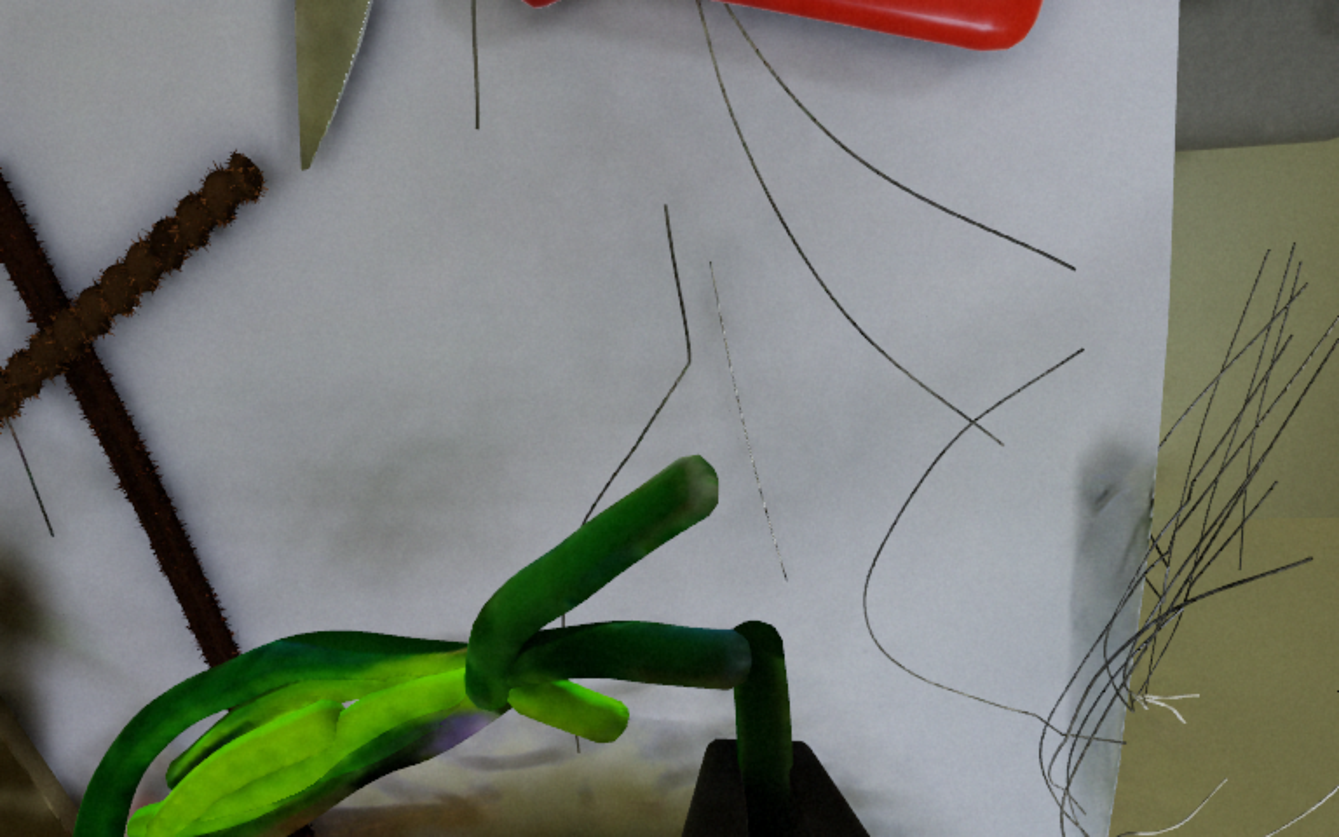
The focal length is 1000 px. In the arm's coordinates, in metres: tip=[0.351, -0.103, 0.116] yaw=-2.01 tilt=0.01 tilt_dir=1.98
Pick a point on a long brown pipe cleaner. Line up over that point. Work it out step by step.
Long brown pipe cleaner: pixel (110, 435)
Going straight down, the gripper lands at: (721, 368)
Gap right in the image ≈ -0.138 m
Gap up in the image ≈ -0.014 m
Image right, in the arm's axes = (cos(yaw), sin(yaw)) = (cos(-2.01), sin(-2.01)) = (-0.425, -0.905)
Image up, in the arm's axes = (-sin(yaw), cos(yaw)) = (0.905, -0.425)
Move = gap right × image right + gap up × image up = -0.138 × (-0.425, -0.905) + (-0.014) × (0.905, -0.425) = (0.046, 0.131) m
Goal = tip + move = (0.351, -0.103) + (0.046, 0.131) = (0.397, 0.028) m
Length of the move = √(0.046² + 0.131²) = 0.139 m
Lined up already (within 0.02 m)? 0.139 ≥ 0.02, so no
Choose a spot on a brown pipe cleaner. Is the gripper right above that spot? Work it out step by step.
Brown pipe cleaner: pixel (89, 314)
Going straight down, the gripper lands at: (721, 368)
Gap right in the image ≈ -0.131 m
Gap up in the image ≈ 0.018 m
Image right, in the arm's axes = (cos(yaw), sin(yaw)) = (cos(-2.01), sin(-2.01)) = (-0.425, -0.905)
Image up, in the arm's axes = (-sin(yaw), cos(yaw)) = (0.905, -0.425)
Move = gap right × image right + gap up × image up = -0.131 × (-0.425, -0.905) + 0.018 × (0.905, -0.425) = (0.072, 0.111) m
Goal = tip + move = (0.351, -0.103) + (0.072, 0.111) = (0.423, 0.008) m
Length of the move = √(0.072² + 0.111²) = 0.132 m
Lined up (within 0.02 m)? 0.132 ≥ 0.02, so no
